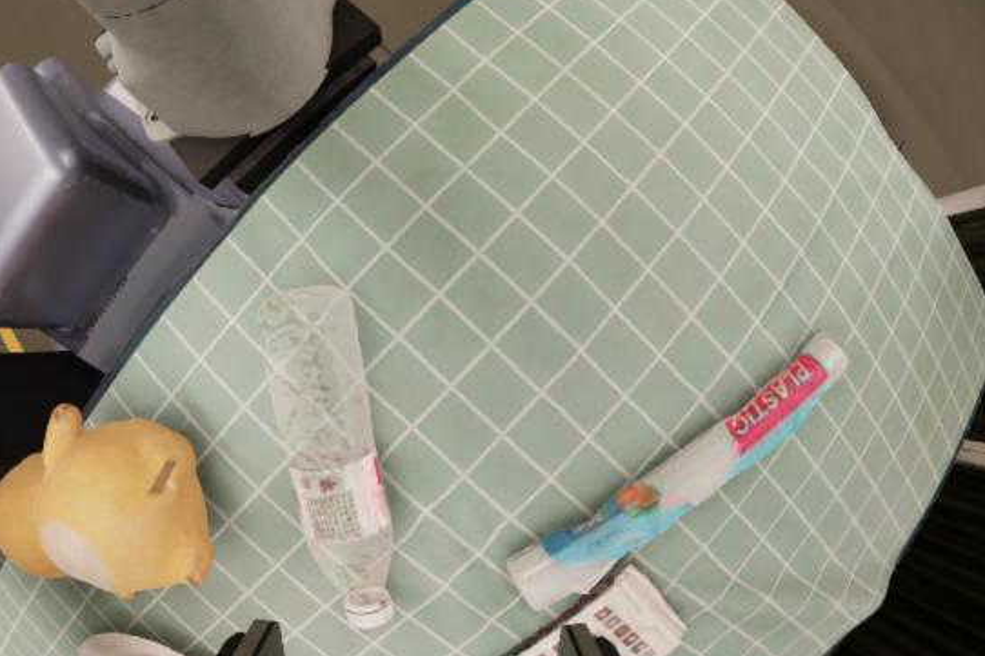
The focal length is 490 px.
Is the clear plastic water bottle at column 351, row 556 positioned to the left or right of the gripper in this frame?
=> Left.
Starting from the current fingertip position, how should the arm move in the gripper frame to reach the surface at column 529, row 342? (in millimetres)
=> Right 68 mm, then up 85 mm, then forward 192 mm.
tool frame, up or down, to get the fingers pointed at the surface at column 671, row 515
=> Down.
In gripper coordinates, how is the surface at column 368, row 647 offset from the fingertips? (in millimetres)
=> Left 46 mm, then down 153 mm, then forward 186 mm.
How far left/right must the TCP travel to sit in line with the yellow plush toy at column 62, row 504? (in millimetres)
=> Left 212 mm.
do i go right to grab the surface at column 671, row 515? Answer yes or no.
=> Yes.
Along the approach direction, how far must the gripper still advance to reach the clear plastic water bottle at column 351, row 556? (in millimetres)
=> 133 mm.
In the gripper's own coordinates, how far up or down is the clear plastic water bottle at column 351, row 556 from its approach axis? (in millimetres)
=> Down 40 mm.
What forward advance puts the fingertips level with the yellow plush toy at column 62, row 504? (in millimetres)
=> 84 mm.
